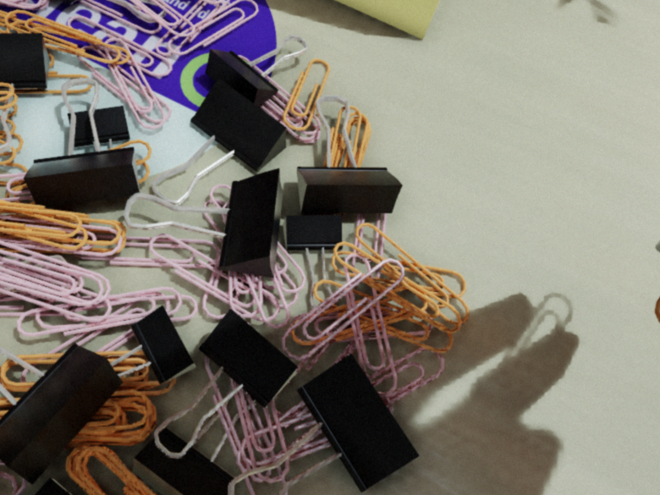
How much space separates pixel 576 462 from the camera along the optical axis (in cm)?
19.1

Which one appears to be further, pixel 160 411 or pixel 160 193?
pixel 160 193

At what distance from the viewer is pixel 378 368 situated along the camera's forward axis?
182 mm

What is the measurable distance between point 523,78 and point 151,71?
0.512 ft

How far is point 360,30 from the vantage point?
0.870 feet

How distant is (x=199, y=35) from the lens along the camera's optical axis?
0.806ft

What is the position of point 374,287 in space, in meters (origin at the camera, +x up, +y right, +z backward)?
(-0.012, 0.014, -0.193)

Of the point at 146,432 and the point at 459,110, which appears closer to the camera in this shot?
the point at 146,432

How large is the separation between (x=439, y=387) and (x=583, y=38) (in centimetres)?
18.9

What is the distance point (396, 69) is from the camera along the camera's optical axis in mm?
257

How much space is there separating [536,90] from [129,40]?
0.169 metres

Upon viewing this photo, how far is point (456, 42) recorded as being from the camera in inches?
10.72

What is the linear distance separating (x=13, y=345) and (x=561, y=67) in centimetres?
24.5

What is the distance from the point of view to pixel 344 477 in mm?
175

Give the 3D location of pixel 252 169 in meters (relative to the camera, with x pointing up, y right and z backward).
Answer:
(0.028, -0.028, -0.219)

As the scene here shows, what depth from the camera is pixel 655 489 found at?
191mm

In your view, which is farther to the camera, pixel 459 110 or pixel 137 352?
pixel 459 110
